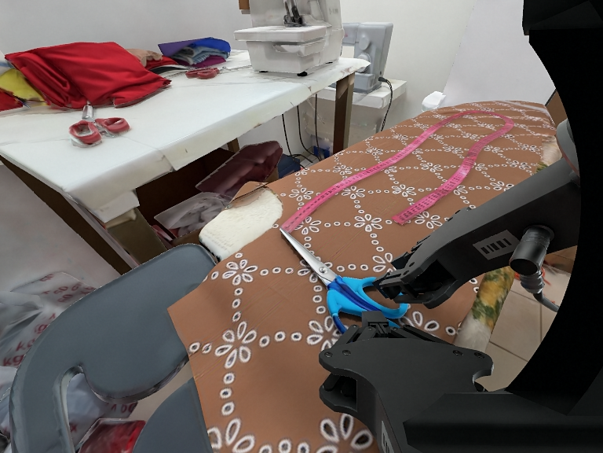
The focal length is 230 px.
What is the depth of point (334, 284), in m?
0.22
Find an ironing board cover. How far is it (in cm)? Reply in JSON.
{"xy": [236, 222], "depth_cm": 30.2}
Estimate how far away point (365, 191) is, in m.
0.36
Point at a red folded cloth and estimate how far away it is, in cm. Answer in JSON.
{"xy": [119, 71], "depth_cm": 50.7}
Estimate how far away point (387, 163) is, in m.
0.42
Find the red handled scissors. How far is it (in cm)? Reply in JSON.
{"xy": [111, 128], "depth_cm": 38.3}
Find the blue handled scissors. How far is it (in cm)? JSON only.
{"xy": [345, 299], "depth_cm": 21.0}
